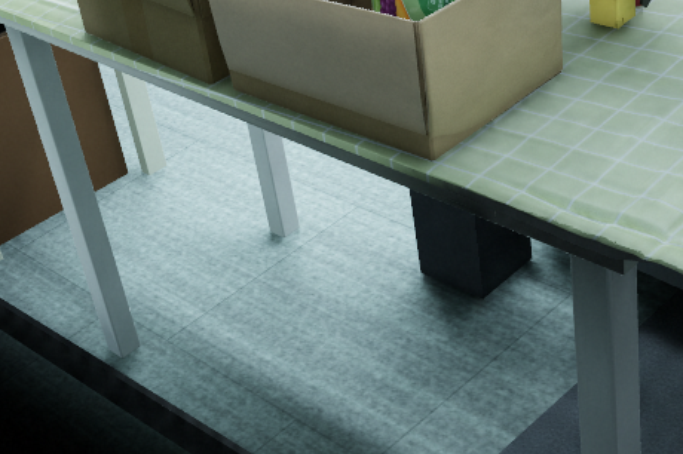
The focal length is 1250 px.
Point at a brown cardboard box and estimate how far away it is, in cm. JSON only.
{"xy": [419, 97], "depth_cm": 116.3}
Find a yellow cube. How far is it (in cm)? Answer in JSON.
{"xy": [621, 6], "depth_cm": 134.3}
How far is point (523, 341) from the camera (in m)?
2.046
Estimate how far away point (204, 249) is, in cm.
245.2
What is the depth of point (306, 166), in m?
2.636
